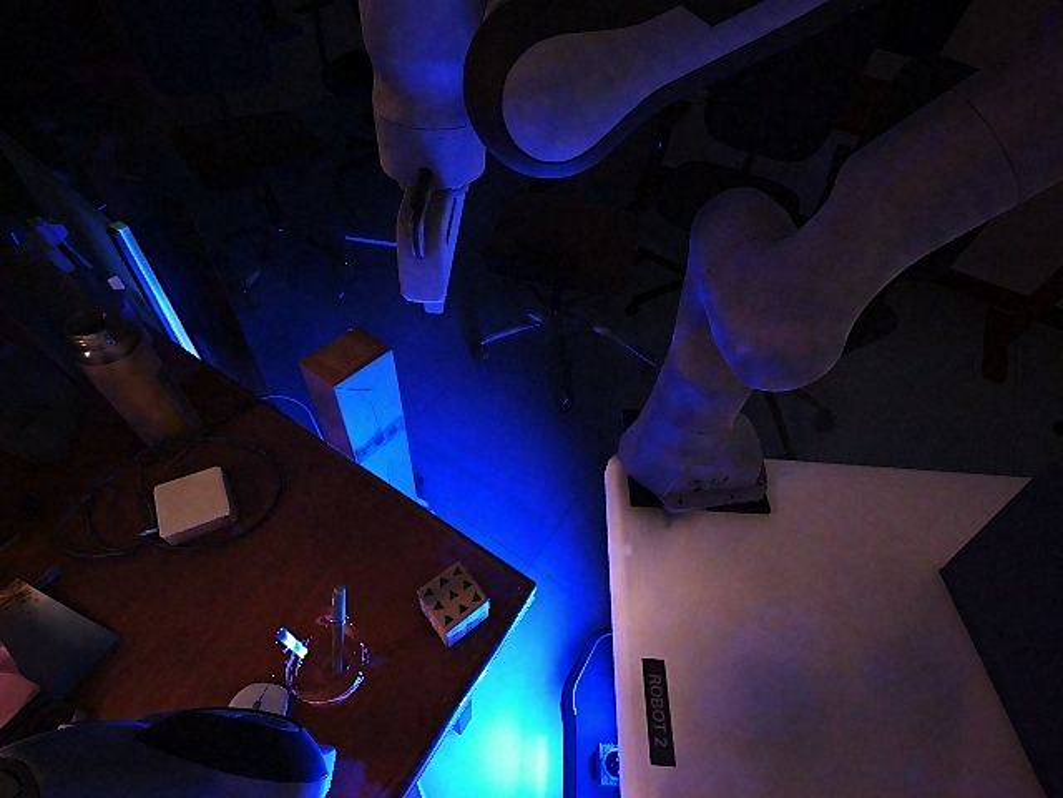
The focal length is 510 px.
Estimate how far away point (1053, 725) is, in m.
0.524
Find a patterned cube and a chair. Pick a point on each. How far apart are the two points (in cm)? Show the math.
Patterned cube: at (457, 600), depth: about 55.7 cm
Chair: at (605, 251), depth: about 159.7 cm
Difference in the image plane: about 74.7 cm
Depth difference = 159.7 - 55.7 = 104.0 cm
Distance = sqrt(difference in the image plane^2 + depth difference^2) = sqrt(74.7^2 + 104.0^2) = 128.0 cm
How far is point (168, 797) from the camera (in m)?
0.261
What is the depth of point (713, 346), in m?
0.592
